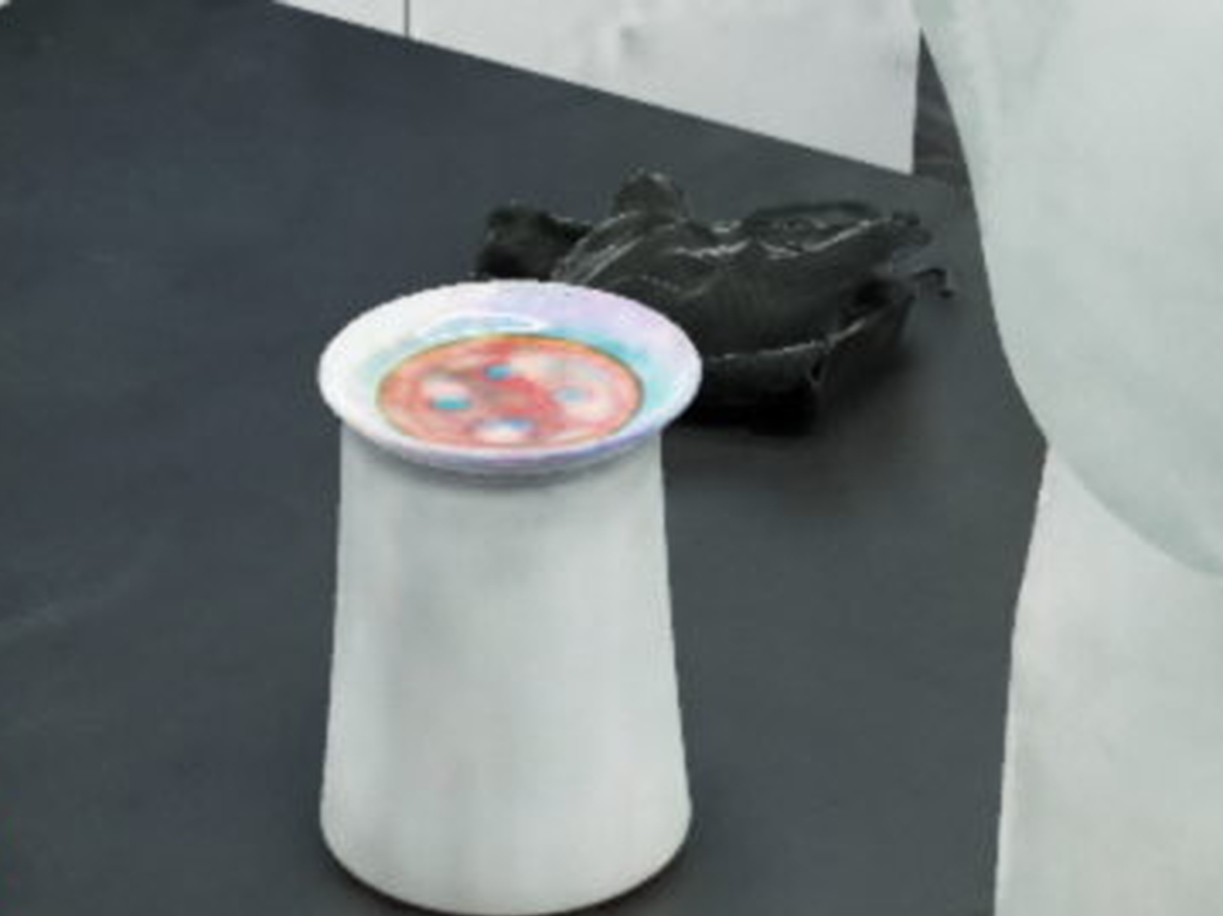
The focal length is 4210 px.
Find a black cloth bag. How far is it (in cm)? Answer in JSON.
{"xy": [802, 332], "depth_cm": 120.7}
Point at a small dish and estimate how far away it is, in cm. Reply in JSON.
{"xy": [570, 362], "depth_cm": 99.0}
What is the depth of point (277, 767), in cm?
105.7
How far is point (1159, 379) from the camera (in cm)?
48.1
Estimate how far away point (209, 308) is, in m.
1.28
